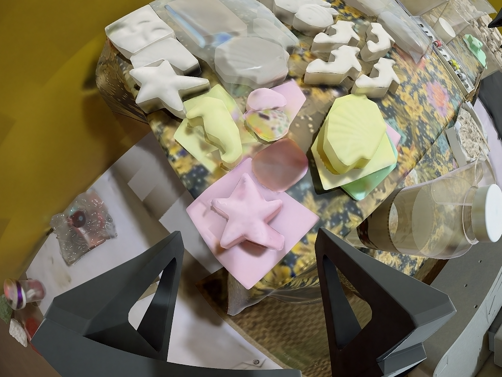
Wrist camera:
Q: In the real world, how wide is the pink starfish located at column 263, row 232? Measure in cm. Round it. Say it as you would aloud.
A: eight centimetres
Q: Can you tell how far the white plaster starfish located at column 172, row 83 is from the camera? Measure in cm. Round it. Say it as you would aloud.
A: seventeen centimetres
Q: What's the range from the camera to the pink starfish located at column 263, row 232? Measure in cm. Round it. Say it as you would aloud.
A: sixteen centimetres
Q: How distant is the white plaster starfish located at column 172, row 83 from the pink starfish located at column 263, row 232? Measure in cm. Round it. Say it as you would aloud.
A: fifteen centimetres
